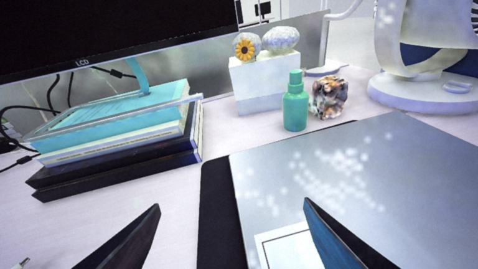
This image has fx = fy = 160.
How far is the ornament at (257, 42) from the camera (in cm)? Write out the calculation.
Actual size ≈ 13.8 cm
Opposite edges: (231, 50), (298, 32)
Apparent size = √((298 − 231)² + (50 − 32)²) = 69 px
Distance = focal length × actual size ÷ apparent size = 160 × 13.8 ÷ 69 = 32.0 cm
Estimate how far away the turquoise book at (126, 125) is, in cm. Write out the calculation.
Actual size ≈ 26.5 cm
Opposite edges: (34, 148), (184, 111)
Apparent size = √((184 − 34)² + (148 − 111)²) = 154 px
Distance = focal length × actual size ÷ apparent size = 160 × 26.5 ÷ 154 = 27.5 cm
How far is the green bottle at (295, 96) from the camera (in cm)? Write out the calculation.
Actual size ≈ 11.5 cm
Opposite edges: (295, 69), (295, 131)
Apparent size = 131 − 69 = 62 px
Distance = focal length × actual size ÷ apparent size = 160 × 11.5 ÷ 62 = 29.7 cm
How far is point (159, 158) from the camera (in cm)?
29.3
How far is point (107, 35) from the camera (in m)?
0.26
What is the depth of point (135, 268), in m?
0.08
